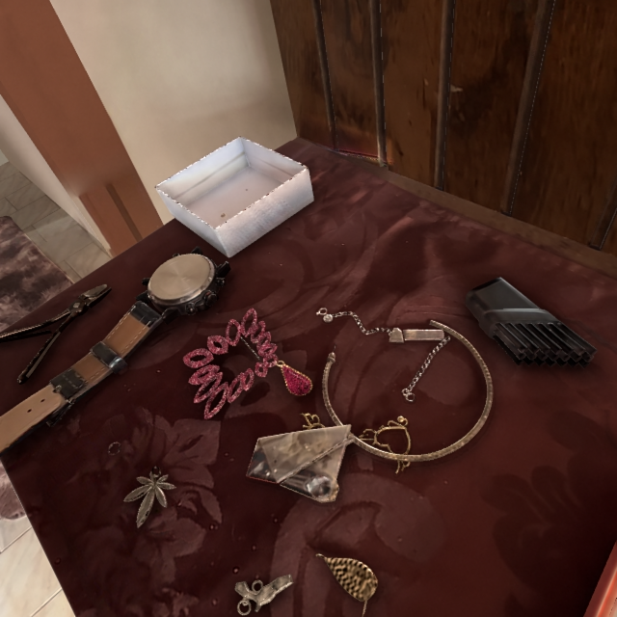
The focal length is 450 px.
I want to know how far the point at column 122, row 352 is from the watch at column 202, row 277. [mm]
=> Estimated: 68 mm.
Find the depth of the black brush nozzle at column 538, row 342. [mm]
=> Approximately 223 mm.
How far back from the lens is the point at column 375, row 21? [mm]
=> 292 mm or so.
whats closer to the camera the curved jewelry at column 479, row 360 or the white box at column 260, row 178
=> The curved jewelry is the nearer one.
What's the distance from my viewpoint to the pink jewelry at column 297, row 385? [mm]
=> I'd say 239 mm.
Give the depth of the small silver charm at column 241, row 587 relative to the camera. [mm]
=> It's roughly 186 mm from the lens.
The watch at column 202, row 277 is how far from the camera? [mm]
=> 297 mm or so.
